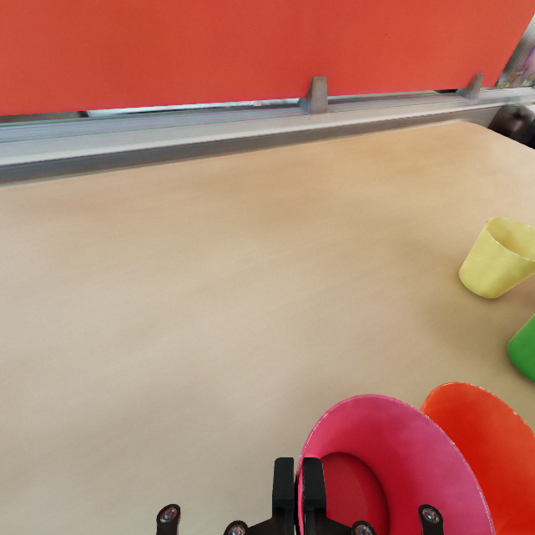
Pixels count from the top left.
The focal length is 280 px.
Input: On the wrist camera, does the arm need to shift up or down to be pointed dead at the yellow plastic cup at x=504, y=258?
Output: up
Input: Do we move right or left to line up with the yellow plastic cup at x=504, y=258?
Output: right
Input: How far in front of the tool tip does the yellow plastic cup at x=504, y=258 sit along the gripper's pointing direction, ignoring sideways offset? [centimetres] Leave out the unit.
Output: 19.1
